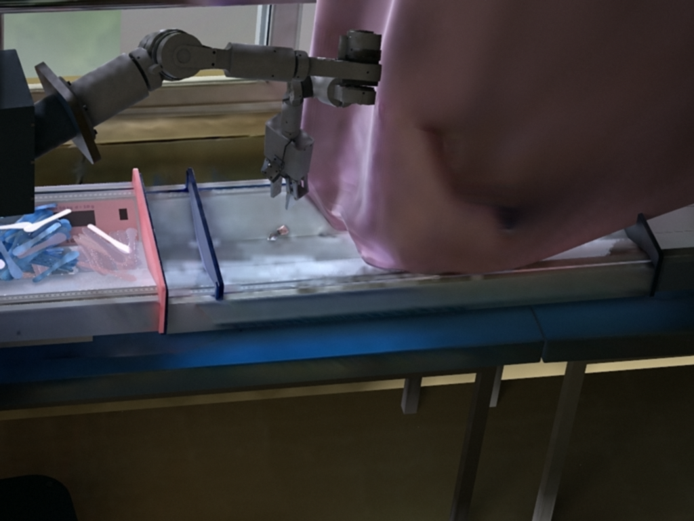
### distance camera the pink end board located at (152, 254)
Measure in m.
3.99 meters.

### Say the depth of the navy board located at (213, 264). Measure in m.
4.04 meters.

### camera to pixel (102, 519) distance pls
Measure in m.
4.49 meters.

### Tell me how far into the scene pixel (217, 460) sits, measured from the camera. Measure in m.
4.67 meters.

### camera to pixel (281, 197) distance pls
Measure in m.
4.30 meters.

### What's the camera depth reading for pixel (254, 518)? Measure in m.
4.54 meters.

### What is the distance between the camera and pixel (409, 397)? Measure in m.
4.81 meters.

